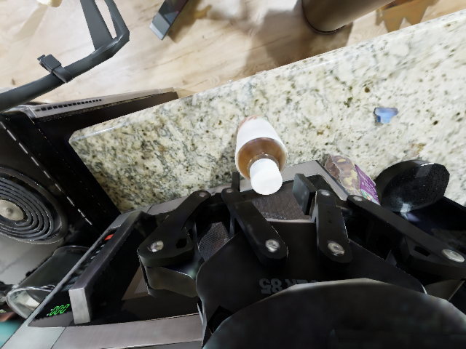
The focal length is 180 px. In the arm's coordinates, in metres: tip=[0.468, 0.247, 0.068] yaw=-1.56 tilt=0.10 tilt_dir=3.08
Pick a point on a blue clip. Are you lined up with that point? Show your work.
Blue clip: at (387, 113)
Where the gripper would land: (262, 167)
Error right in the picture ≈ 0.243 m
Error up in the picture ≈ 0.033 m
Picture right, in the arm's axes = (cos(yaw), sin(yaw)) = (cos(-1.56), sin(-1.56)) = (0.011, -1.000)
Picture up, in the arm's axes = (-sin(yaw), cos(yaw)) = (1.000, 0.011)
Move = error right × picture right + error up × picture up = 0.243 × (0.011, -1.000) + 0.033 × (1.000, 0.011) = (0.036, -0.243) m
Goal = tip + move = (0.468, 0.247) + (0.036, -0.243) = (0.504, 0.004) m
Length of the move = √(0.036² + (-0.243)²) = 0.246 m
Lined up (within 0.02 m)? 0.246 ≥ 0.02, so no
